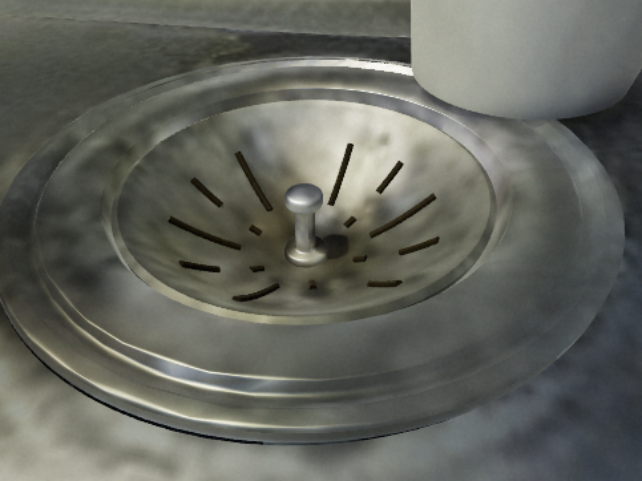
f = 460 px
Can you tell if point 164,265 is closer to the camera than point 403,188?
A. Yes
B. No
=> A. Yes
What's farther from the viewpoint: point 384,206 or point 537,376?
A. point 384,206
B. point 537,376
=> A. point 384,206
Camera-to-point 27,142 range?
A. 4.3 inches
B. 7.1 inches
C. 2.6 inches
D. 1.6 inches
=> A. 4.3 inches
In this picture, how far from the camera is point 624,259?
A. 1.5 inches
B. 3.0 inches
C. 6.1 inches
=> B. 3.0 inches
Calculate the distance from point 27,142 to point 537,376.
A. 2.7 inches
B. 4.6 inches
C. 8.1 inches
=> B. 4.6 inches
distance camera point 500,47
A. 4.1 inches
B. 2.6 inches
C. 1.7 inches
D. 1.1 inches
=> A. 4.1 inches
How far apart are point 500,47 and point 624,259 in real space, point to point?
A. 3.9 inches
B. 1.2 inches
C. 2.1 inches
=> C. 2.1 inches
